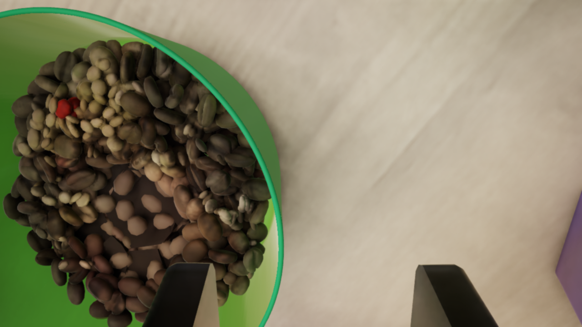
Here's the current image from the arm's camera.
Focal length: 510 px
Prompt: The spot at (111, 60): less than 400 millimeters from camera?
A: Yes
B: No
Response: A

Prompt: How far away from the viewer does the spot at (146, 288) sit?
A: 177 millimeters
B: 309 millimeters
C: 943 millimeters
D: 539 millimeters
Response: A

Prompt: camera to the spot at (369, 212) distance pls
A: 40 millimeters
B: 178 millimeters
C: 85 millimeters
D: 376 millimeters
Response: B

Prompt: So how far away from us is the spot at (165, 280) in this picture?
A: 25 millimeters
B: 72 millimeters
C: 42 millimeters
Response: B

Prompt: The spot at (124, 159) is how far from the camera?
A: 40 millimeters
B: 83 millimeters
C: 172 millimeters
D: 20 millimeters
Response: C

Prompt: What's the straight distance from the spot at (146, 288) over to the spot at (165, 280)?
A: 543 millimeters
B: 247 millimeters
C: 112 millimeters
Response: C

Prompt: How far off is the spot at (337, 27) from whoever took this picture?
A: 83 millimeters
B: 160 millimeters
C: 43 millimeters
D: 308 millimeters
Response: B

